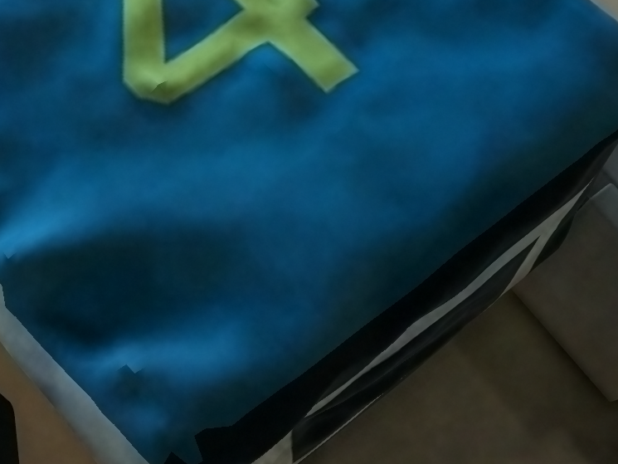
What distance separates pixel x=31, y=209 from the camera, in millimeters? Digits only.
87
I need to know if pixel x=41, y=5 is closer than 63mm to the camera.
No
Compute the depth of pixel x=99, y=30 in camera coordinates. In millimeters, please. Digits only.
96
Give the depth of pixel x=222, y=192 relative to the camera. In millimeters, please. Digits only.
87
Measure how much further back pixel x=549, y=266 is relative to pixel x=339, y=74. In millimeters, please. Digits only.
56
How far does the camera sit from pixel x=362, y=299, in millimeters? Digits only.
84
